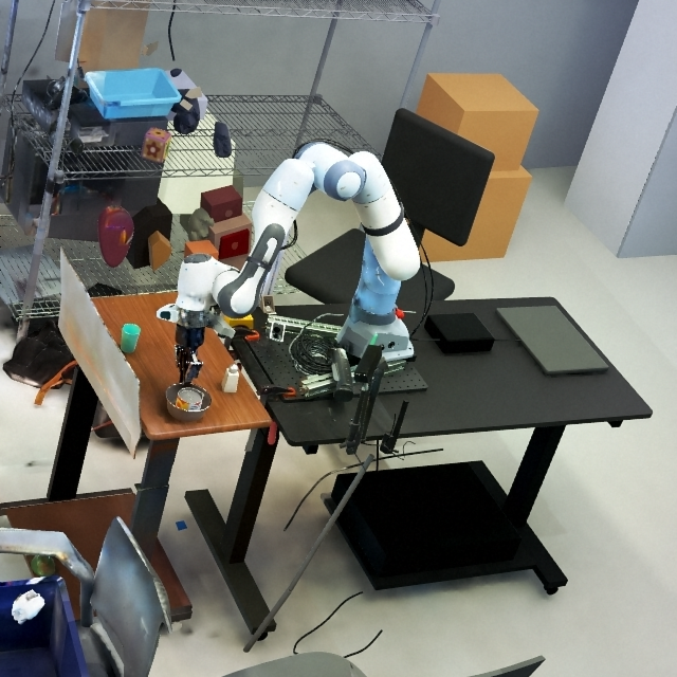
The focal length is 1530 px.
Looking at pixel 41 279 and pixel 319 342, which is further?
pixel 41 279

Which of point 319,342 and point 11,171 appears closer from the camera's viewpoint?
point 319,342

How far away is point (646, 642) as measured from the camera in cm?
487.0

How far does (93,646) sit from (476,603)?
1.569 m

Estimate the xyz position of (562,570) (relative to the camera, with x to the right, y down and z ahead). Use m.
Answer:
(0.742, 0.770, 5.060)

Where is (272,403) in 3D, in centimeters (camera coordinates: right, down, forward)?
(-17.7, 17.4, 408.2)

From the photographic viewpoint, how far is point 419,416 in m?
4.205

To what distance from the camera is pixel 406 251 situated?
4.013 meters

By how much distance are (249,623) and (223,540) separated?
0.300m

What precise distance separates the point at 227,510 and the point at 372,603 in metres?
0.567

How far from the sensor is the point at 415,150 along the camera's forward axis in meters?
5.353

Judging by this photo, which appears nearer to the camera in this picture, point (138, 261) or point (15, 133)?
point (15, 133)

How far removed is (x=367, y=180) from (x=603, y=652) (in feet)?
5.921

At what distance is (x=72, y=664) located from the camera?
336.4 centimetres

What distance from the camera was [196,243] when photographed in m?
5.521

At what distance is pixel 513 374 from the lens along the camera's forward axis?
449.6 cm

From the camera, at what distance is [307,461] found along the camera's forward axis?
17.090 feet

